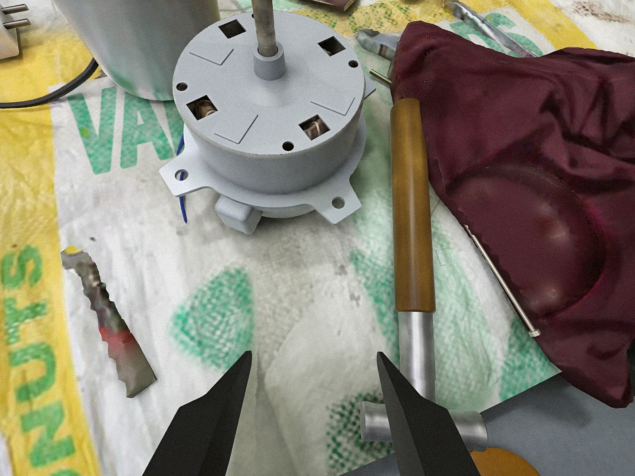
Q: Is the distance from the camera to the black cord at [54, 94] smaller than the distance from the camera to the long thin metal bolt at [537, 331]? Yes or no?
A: no
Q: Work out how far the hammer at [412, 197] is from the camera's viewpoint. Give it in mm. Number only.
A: 194
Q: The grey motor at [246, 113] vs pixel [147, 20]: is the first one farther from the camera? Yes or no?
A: no
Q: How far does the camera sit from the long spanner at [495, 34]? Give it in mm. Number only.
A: 288
